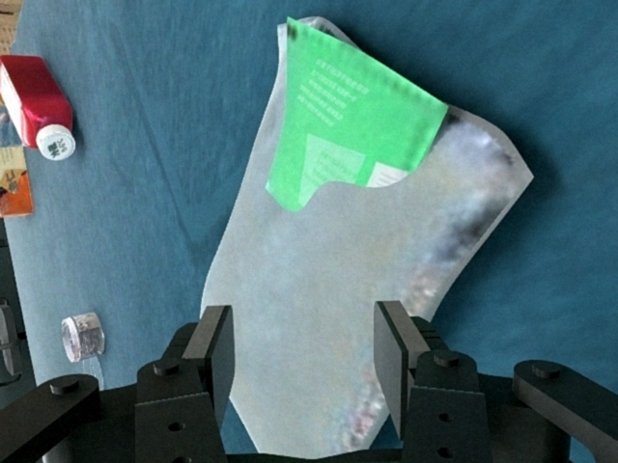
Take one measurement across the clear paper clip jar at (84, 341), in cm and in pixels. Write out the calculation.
Real size ≈ 5.8 cm
Opposite edges: (78, 315), (88, 358)
Apparent size = sqrt((88 - 78)^2 + (358 - 315)^2) = 44 px
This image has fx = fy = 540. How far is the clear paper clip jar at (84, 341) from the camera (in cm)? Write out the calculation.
Distance from the camera = focal length * real size / apparent size = 540 * 5.8 / 44 = 71.2 cm
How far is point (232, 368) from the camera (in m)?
0.152
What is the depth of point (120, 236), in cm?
60.2
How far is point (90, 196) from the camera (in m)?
0.672
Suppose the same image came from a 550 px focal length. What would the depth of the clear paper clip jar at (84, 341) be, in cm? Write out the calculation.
Distance from the camera = focal length * real size / apparent size = 550 * 5.8 / 44 = 72.5 cm
